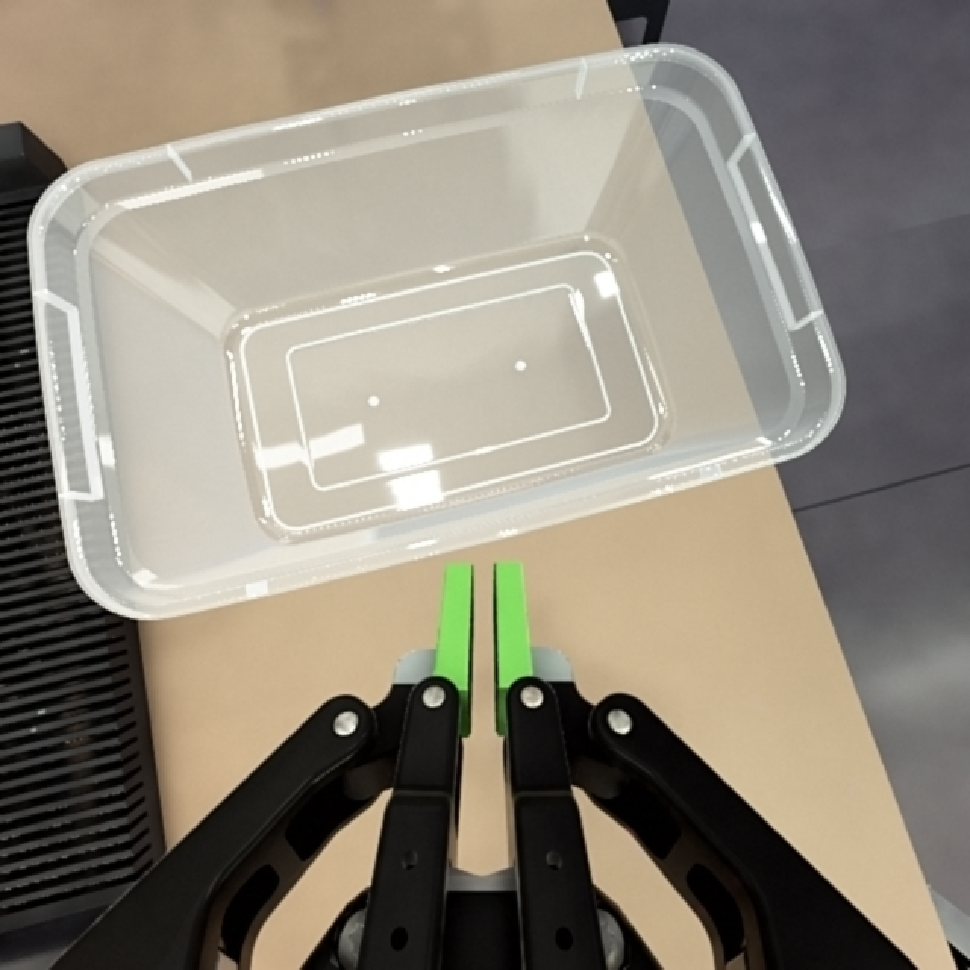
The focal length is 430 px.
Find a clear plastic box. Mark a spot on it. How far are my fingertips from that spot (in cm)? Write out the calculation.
Where the fingertips would meet: at (483, 591), depth: about 14.2 cm
Clear plastic box: at (584, 203), depth: about 27.7 cm
Ahead = object depth - fingertip depth = 27.7 - 14.2 = 13.5 cm
Right of the fingertips: about 6.4 cm
Down from the fingertips: about -21.4 cm
Total distance = sqrt(ahead^2 + right^2 + down^2) = sqrt(13.5^2 + 6.4^2 + (-21.4)^2) = 26.1 cm
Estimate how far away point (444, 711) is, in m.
0.095
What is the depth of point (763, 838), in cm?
7.5
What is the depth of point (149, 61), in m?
0.323
